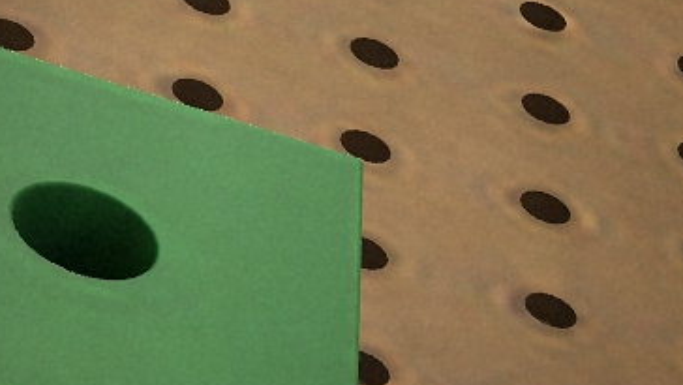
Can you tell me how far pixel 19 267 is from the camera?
16.90 inches

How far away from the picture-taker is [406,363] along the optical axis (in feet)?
1.832

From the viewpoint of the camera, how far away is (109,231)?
44.7 centimetres

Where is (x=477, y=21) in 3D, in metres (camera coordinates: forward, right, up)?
(0.636, 0.020, 0.025)

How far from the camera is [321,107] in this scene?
0.601m

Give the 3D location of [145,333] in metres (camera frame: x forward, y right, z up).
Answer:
(0.428, -0.019, -0.014)

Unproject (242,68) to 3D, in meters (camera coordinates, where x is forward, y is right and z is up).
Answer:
(0.603, -0.014, 0.017)

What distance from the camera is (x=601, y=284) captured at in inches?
23.21

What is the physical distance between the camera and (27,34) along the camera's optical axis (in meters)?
0.592

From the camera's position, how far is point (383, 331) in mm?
562

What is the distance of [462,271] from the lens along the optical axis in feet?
1.904

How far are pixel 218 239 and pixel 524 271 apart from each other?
0.475ft

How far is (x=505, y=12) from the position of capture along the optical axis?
641mm
